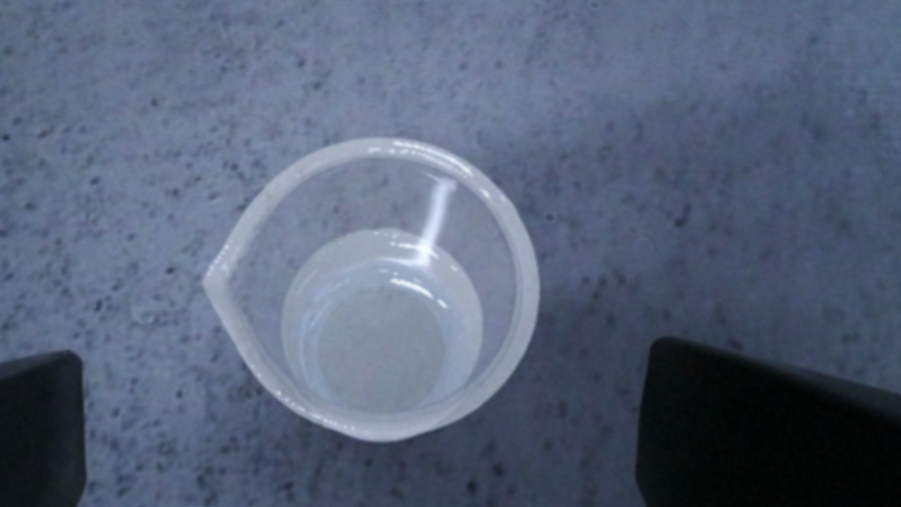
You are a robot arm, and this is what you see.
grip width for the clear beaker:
4.9cm
